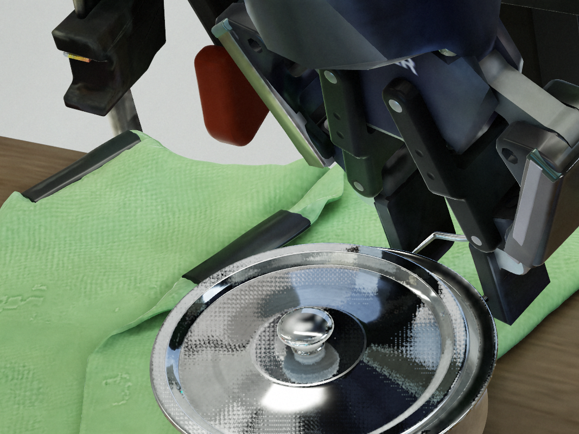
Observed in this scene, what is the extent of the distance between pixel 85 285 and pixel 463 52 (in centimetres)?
23.6

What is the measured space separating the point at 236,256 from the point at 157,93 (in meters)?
1.35

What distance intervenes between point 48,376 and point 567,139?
23.5 centimetres

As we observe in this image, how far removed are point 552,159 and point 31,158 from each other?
312mm

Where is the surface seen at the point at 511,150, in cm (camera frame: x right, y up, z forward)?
(6.1, 1.8, 61.3)

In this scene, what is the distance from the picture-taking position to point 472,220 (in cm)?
65.9

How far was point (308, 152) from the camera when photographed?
70.2cm

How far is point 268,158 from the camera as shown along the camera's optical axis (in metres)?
2.02

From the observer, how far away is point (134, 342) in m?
0.77

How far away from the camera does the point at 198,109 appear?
82.41 inches

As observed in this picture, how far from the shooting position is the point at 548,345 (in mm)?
738

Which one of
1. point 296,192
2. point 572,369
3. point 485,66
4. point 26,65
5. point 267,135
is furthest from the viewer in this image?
point 26,65

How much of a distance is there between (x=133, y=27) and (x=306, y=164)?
22.4 centimetres

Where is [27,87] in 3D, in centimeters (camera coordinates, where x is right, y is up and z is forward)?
(-25.3, 12.5, 216.8)

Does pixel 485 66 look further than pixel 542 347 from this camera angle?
No

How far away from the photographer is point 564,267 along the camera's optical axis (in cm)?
75.4

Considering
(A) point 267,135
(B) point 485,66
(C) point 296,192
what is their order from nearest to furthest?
1. (B) point 485,66
2. (C) point 296,192
3. (A) point 267,135

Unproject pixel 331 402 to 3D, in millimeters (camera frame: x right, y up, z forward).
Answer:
(12, -54, 658)

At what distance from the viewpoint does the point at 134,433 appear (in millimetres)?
735

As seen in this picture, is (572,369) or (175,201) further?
(175,201)

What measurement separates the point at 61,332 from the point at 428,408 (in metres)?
0.18

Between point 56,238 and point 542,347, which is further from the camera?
point 56,238

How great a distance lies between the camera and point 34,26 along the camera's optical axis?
88.53 inches
